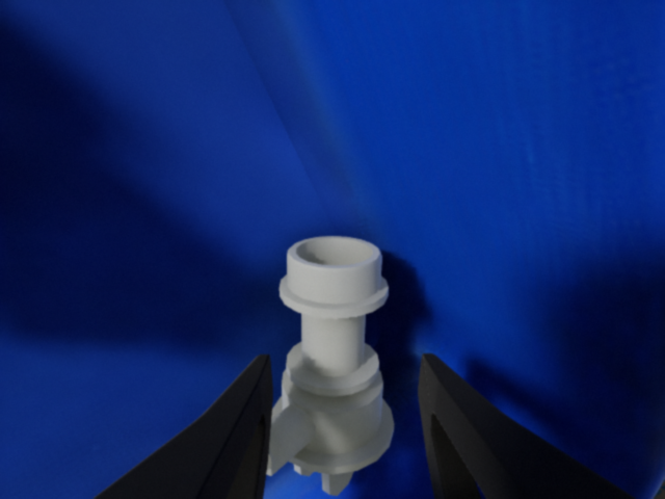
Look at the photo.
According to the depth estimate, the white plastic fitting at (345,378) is 12.5 centimeters from the camera.
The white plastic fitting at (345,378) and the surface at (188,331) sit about 4.7 centimeters from each other.
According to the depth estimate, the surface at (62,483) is 12.8 centimeters from the camera.
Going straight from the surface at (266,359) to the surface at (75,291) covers 4.9 centimeters.
